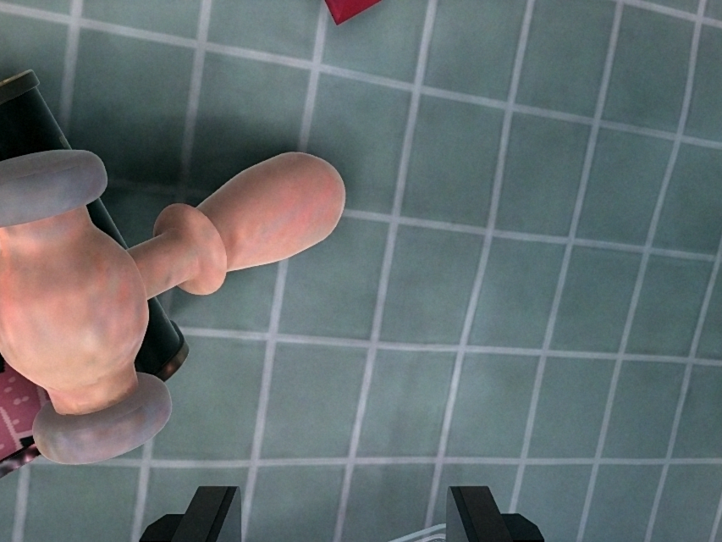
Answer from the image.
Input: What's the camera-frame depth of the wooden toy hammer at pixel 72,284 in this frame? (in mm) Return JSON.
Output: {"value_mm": 205}
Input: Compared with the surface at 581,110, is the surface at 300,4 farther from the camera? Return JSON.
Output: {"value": false}
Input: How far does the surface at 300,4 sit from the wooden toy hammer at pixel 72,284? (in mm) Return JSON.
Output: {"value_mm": 137}
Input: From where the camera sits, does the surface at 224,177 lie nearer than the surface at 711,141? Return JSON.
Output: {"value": true}
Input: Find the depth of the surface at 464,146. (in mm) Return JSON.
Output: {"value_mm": 329}
